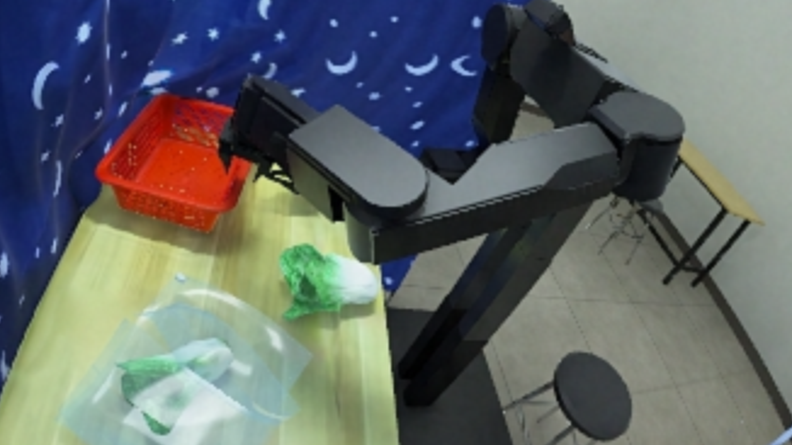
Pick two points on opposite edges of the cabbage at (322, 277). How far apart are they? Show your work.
Actual size ≈ 14.7 cm
Endpoints: (289, 283), (371, 270)
Apparent size = √((371 - 289)² + (283 - 270)²) = 83 px
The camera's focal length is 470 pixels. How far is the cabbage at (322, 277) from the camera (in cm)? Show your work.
Depth = focal length × actual size / apparent size = 470 × 14.7 / 83 = 83.2 cm
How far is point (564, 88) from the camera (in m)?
0.632
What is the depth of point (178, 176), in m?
0.972
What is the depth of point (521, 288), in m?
0.938
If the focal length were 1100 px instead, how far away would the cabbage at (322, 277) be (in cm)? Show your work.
Depth = focal length × actual size / apparent size = 1100 × 14.7 / 83 = 194.8 cm
